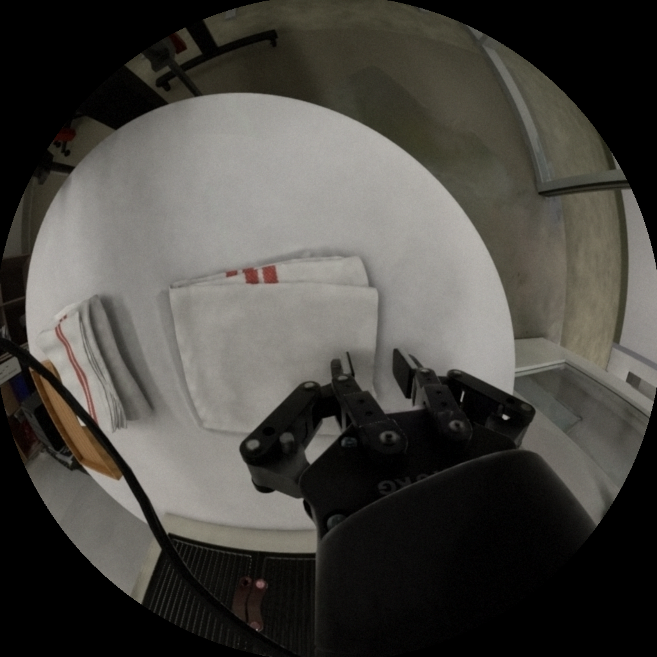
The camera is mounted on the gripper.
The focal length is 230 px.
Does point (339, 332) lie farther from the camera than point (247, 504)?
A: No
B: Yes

A

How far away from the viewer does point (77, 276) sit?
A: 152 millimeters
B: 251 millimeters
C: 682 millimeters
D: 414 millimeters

A

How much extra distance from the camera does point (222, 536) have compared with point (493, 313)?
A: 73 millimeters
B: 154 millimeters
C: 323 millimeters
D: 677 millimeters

A

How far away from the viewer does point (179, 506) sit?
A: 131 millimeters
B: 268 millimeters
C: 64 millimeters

B

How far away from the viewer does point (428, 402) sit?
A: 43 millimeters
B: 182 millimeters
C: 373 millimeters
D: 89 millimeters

D

